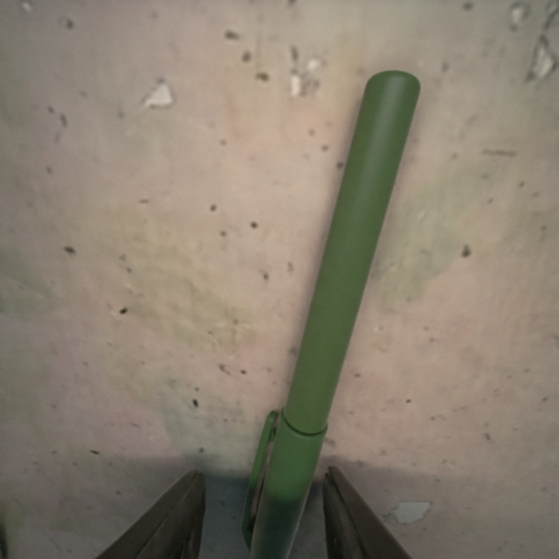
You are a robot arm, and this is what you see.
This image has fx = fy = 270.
real distance the green pen cap @ 286,495 to pixel 438,65 = 107 millimetres
3D dist pixel 58,235 to pixel 255,157 = 55 millimetres
the green pen cap @ 286,495 depth estimate = 74 millimetres
measured distance pixel 257,461 to pixel 442,243 = 78 millimetres
pixel 438,65 range from camera = 54 millimetres
viewer distance to pixel 170,390 = 83 millimetres
